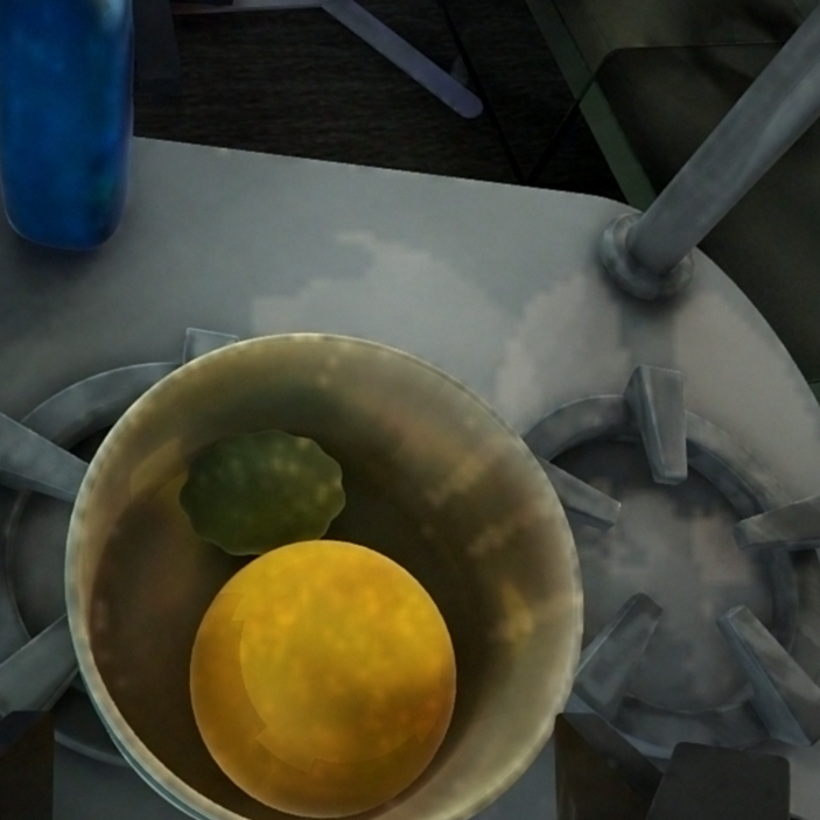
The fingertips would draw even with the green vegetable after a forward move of 0.095 m.
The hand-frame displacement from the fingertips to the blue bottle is 0.070 m left, 0.153 m up and 0.124 m forward.
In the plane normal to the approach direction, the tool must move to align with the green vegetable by 0.009 m left and 0.042 m up.
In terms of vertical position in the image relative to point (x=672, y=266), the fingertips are further down.
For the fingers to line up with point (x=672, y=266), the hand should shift 0.154 m right.
